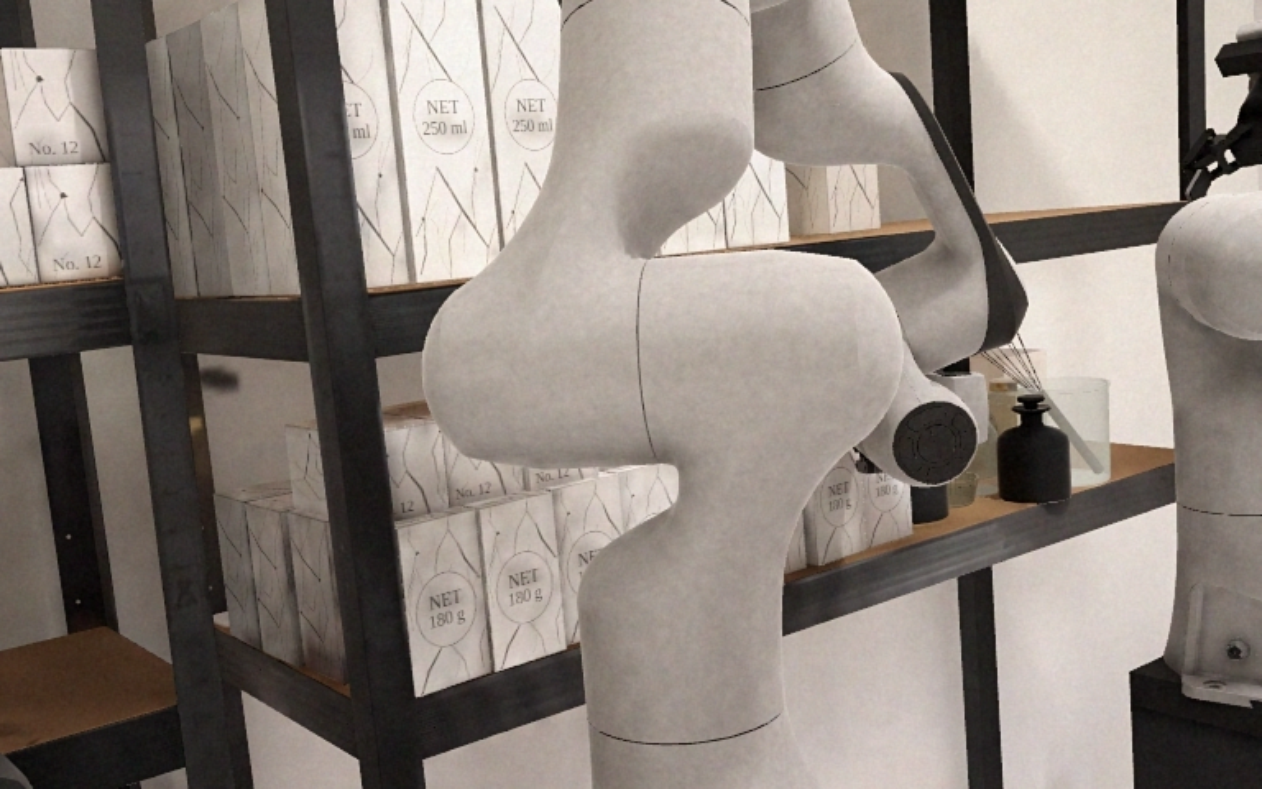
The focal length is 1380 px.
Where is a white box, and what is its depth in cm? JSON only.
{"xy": [64, 221], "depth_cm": 103.2}
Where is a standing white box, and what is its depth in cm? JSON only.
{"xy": [533, 617], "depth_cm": 120.0}
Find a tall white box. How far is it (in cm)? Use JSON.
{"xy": [419, 97], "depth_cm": 115.2}
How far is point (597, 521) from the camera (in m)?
1.249
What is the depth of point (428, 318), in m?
1.123
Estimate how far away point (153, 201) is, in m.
1.061
